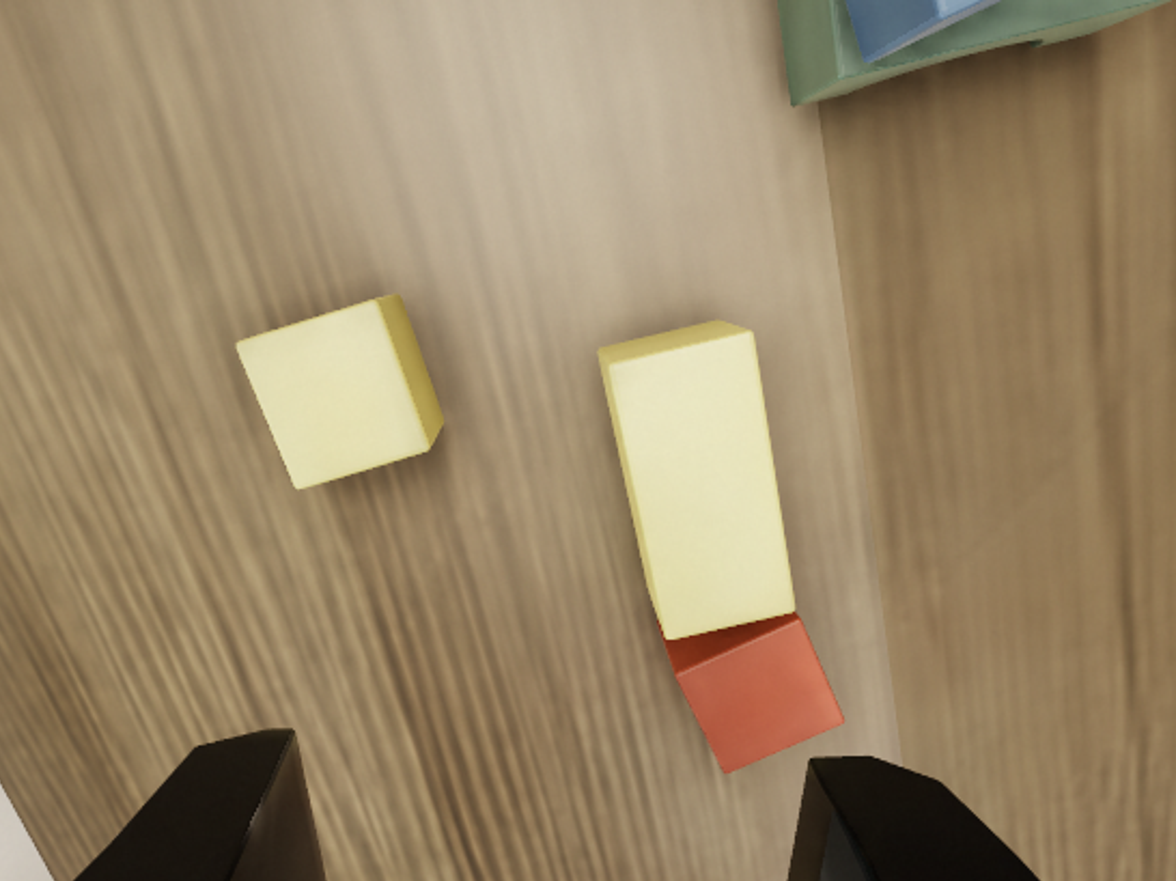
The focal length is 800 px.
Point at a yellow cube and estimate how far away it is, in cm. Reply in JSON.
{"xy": [337, 362], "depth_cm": 14.8}
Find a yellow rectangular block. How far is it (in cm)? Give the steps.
Pixel: (686, 401)
Opposite edges: (672, 329), (735, 624)
Size in the image = √((735 - 672)² + (624 - 329)²) = 302 px
Actual size ≈ 6.2 cm
Depth = focal length × actual size / size in the image = 800 × 6.2 / 302 = 16.4 cm
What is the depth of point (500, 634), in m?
0.197
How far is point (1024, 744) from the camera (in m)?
0.214
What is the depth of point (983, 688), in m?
0.208
